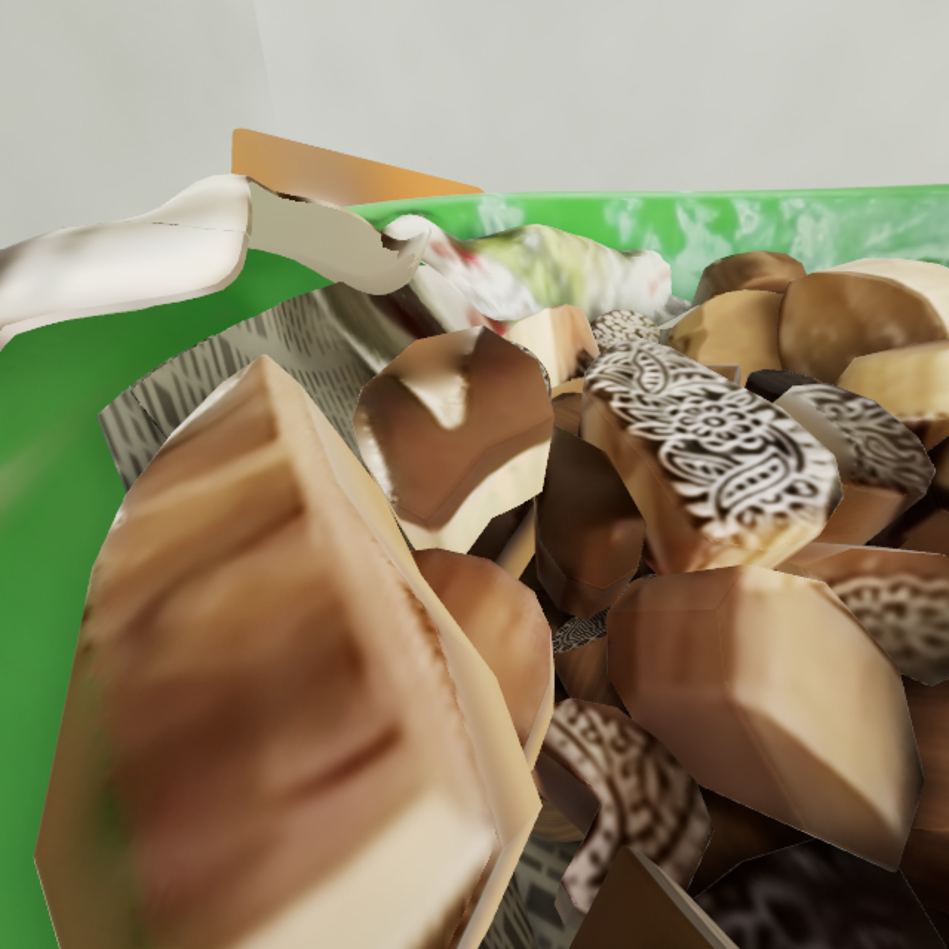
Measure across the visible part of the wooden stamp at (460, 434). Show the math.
True span ≈ 4.4 cm
Edges: (397, 357), (518, 505)
Apparent span = √((518 - 397)² + (505 - 357)²) = 191 px
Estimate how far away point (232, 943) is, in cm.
2.7
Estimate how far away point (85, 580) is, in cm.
4.9
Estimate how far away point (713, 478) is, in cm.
9.0
